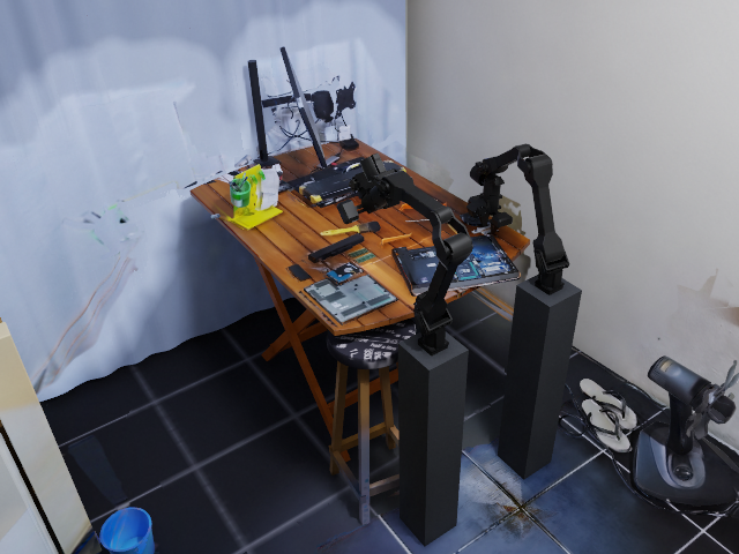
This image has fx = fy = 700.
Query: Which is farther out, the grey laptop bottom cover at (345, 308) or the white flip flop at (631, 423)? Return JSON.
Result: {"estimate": "white flip flop"}
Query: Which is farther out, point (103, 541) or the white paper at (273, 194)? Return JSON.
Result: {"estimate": "white paper at (273, 194)"}
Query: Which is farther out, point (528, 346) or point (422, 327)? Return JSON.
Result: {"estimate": "point (528, 346)"}
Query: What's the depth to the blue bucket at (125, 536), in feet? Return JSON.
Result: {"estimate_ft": 7.9}
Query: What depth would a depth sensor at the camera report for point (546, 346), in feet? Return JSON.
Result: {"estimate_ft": 7.2}
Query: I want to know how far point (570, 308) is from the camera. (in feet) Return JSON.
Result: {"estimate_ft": 7.1}
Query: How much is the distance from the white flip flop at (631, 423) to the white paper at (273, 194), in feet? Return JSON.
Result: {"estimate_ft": 5.4}
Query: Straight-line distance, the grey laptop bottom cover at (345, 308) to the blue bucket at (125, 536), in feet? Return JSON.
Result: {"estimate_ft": 3.7}
